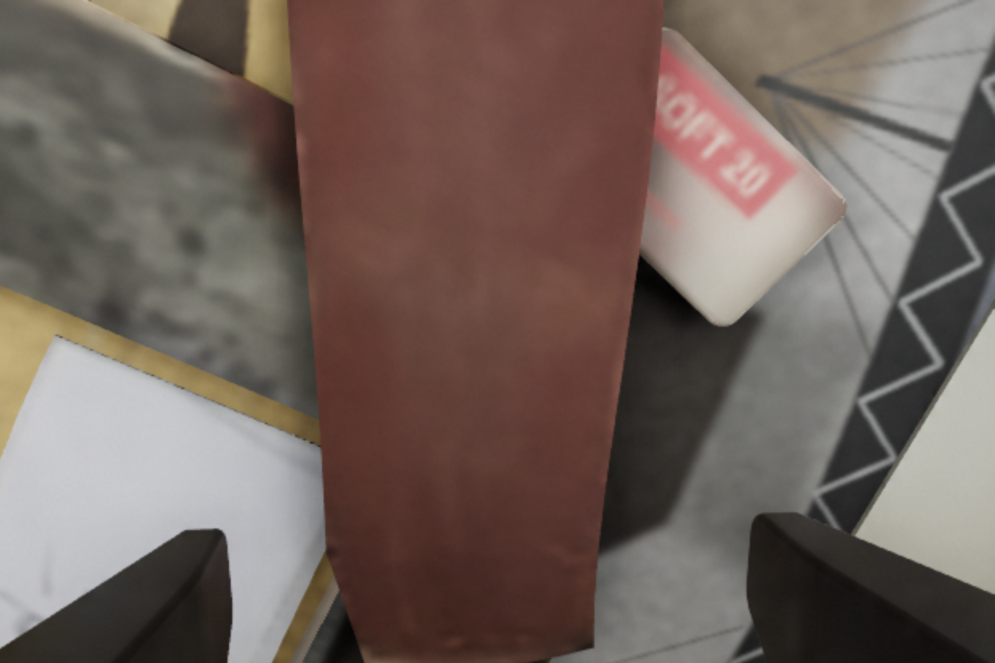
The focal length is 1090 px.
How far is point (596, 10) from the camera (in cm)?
11.4
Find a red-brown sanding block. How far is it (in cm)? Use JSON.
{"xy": [497, 237], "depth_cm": 12.0}
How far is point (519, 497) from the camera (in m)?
0.13
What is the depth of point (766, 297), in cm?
13.8
